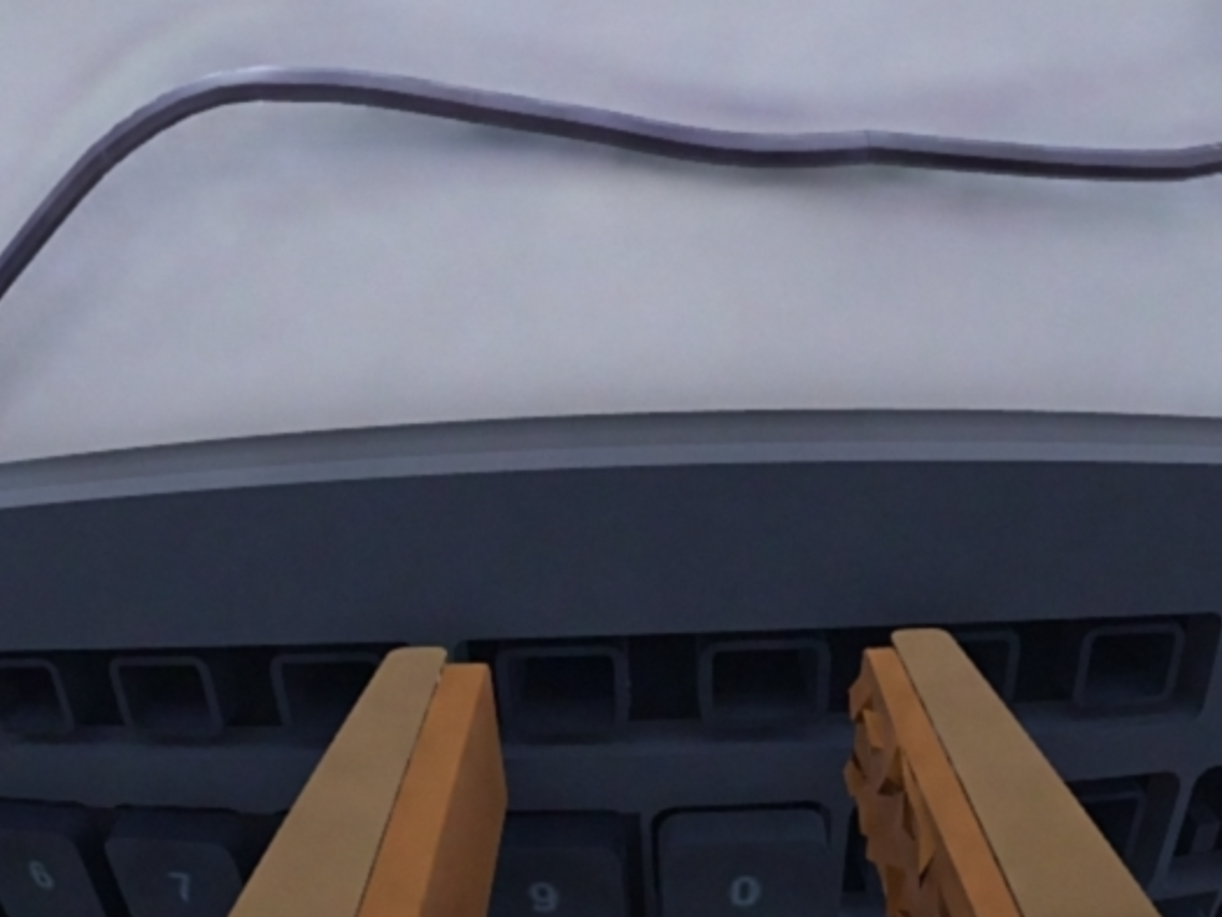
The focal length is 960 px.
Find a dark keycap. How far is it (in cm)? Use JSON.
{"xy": [711, 908], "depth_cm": 8.9}
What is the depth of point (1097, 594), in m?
0.081
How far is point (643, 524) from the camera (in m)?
0.077
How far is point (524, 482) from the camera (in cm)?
7.5
